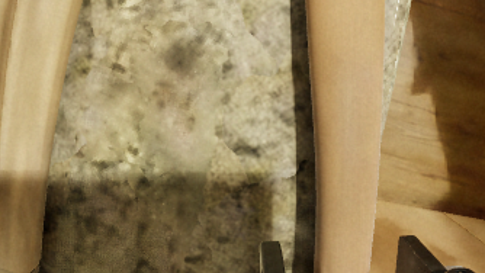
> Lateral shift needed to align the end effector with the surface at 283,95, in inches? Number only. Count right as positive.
-0.9
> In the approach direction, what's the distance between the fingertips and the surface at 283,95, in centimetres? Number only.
0.5
